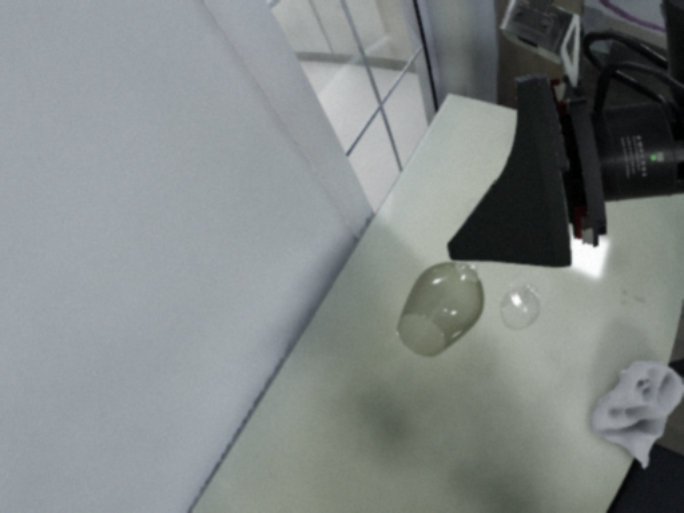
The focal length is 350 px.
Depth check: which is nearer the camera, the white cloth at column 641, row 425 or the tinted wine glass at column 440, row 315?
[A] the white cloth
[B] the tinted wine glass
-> B
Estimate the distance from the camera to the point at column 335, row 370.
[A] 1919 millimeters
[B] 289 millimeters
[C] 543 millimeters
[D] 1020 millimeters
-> C
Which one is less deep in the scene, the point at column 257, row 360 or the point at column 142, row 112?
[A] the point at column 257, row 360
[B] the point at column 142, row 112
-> B
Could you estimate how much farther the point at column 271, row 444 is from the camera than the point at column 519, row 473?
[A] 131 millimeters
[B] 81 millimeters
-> A
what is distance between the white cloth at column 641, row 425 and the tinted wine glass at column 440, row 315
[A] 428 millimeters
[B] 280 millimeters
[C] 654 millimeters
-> A
